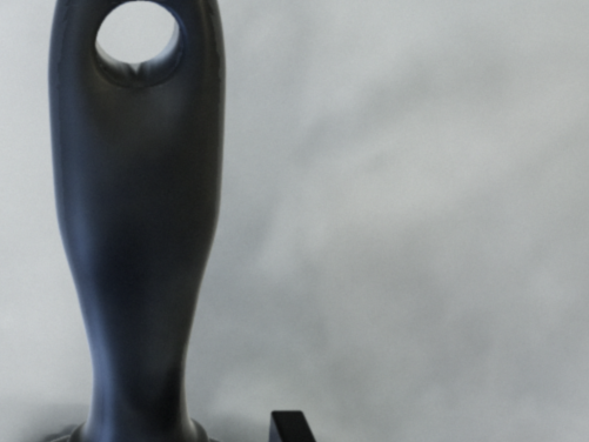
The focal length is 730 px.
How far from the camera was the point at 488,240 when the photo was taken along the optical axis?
28.4cm

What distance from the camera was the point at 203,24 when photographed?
4.88 inches

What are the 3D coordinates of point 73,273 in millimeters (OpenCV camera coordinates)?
(-46, 11, 146)

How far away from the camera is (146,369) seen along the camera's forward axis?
0.528 feet

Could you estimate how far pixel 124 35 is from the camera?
0.24m

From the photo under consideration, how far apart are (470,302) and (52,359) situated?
156 mm

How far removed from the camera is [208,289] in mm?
264

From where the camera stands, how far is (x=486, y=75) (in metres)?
0.27

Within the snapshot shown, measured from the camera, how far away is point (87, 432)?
179 mm

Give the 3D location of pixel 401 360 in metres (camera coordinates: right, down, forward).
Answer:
(0.038, 0.053, 0.288)

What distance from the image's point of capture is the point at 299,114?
0.26 m

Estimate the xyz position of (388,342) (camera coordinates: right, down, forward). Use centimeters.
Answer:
(3.3, 4.6, 28.5)

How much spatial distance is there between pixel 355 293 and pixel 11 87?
5.64 inches

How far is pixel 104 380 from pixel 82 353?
4.04 inches

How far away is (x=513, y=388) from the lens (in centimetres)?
30.1
